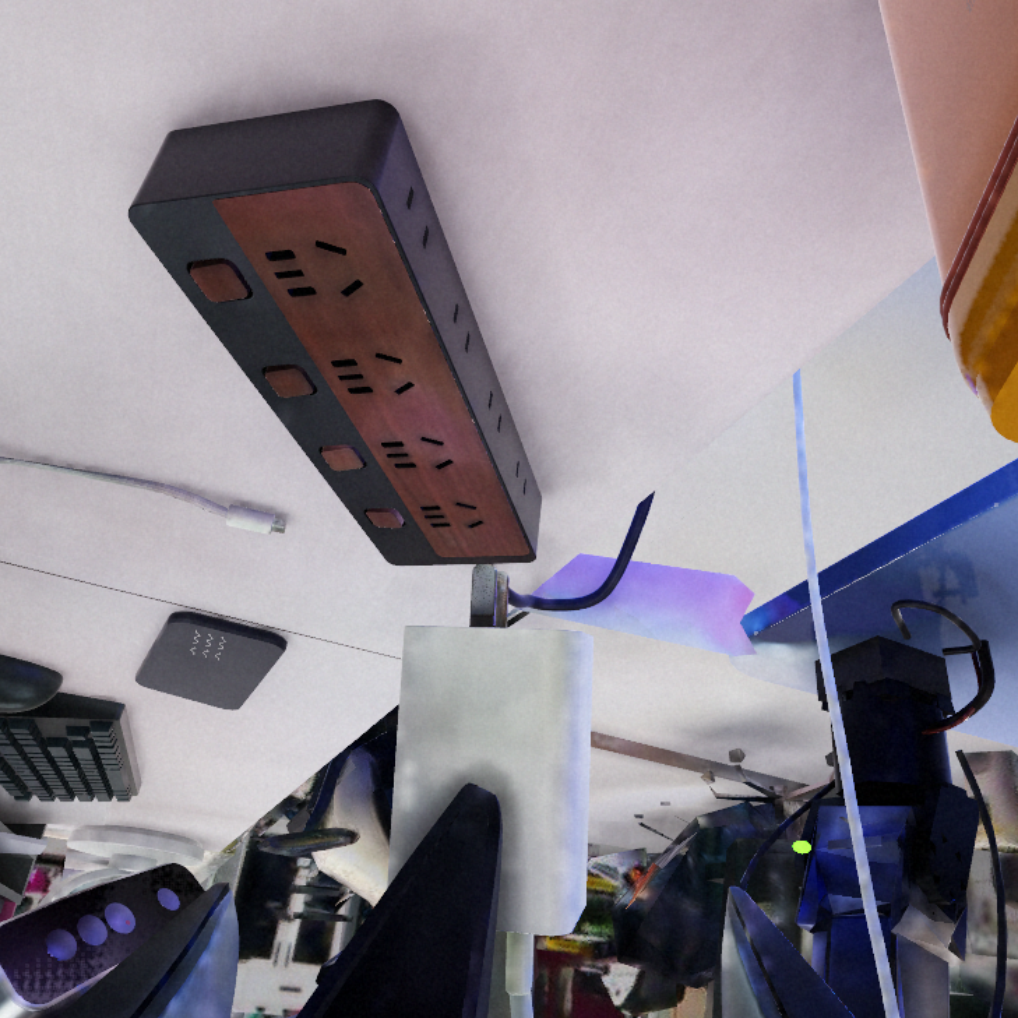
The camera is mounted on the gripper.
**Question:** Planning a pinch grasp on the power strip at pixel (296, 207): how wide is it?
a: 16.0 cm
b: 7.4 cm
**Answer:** b: 7.4 cm

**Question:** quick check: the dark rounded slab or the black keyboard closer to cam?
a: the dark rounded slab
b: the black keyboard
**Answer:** a: the dark rounded slab

